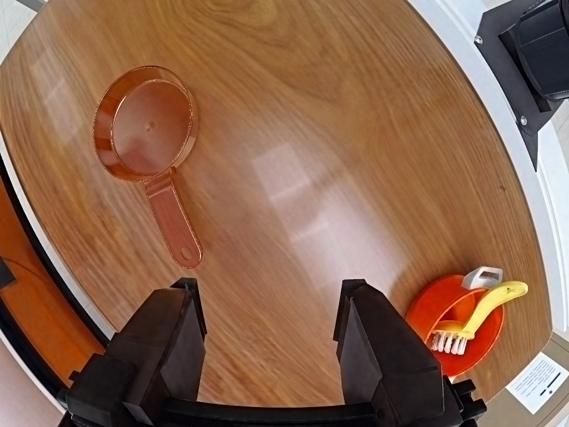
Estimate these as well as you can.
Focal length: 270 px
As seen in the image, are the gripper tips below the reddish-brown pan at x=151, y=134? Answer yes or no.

yes

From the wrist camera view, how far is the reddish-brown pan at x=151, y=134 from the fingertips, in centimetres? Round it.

roughly 16 cm

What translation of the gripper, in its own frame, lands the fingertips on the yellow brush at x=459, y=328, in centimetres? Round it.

right by 14 cm, down by 8 cm, forward by 6 cm

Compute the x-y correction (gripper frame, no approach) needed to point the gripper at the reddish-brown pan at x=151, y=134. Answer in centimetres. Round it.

left by 9 cm, up by 5 cm

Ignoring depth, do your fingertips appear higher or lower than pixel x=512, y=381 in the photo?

higher

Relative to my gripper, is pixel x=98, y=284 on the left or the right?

left

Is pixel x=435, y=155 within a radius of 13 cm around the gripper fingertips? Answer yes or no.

no

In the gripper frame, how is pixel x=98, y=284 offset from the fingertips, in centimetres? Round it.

left by 16 cm, down by 7 cm, forward by 10 cm

